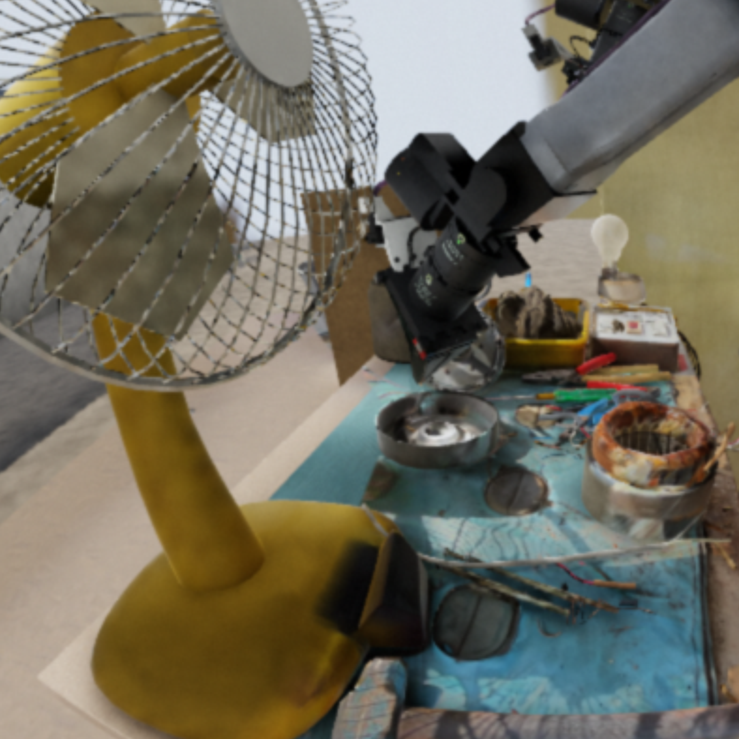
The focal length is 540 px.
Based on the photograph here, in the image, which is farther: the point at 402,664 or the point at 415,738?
the point at 402,664

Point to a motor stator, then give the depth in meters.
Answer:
[631,475], 0.385 meters

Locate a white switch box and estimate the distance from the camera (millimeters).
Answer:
[648, 332], 705 millimeters

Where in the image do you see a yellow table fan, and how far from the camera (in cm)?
[231,599], 31.8 cm

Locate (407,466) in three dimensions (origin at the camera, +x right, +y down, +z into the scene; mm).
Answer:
(39, 96, 529)

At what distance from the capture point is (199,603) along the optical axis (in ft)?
1.041

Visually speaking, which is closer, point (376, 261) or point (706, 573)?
point (706, 573)

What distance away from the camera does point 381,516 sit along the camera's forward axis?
0.426m

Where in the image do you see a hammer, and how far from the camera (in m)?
(649, 738), 0.209 m

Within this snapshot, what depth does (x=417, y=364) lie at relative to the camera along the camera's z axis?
1.841ft

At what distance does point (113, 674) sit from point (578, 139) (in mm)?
457

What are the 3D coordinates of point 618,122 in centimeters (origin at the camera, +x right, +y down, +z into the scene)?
(15.3, -15.2, 28.4)

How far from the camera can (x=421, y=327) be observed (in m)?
0.485

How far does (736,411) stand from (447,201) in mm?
915

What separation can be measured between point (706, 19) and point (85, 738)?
85.34 inches

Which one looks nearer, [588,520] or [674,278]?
[588,520]

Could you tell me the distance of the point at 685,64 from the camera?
0.235m

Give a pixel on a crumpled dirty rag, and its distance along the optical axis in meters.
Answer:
(526, 316), 0.722 meters

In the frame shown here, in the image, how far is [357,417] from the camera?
0.656 meters

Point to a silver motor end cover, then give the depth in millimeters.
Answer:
[449,413], 631 millimeters

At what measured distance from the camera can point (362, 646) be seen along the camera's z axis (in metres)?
0.314

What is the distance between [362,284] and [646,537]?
0.758 meters

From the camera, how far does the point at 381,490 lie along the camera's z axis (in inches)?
19.79
